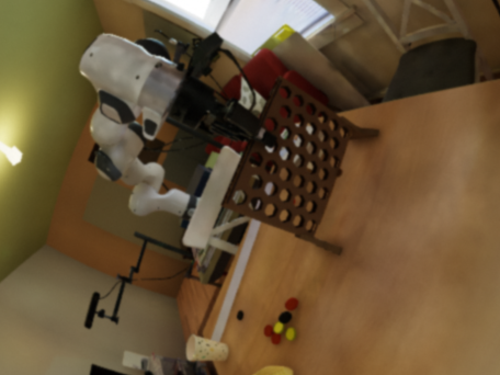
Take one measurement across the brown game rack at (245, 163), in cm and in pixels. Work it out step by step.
True span ≈ 25.8 cm
Edges: (280, 229), (330, 109)
Span in pixels = √((330 − 280)² + (229 − 109)²) = 130 px
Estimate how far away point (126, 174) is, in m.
0.803
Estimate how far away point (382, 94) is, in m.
1.605
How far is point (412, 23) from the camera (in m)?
0.937
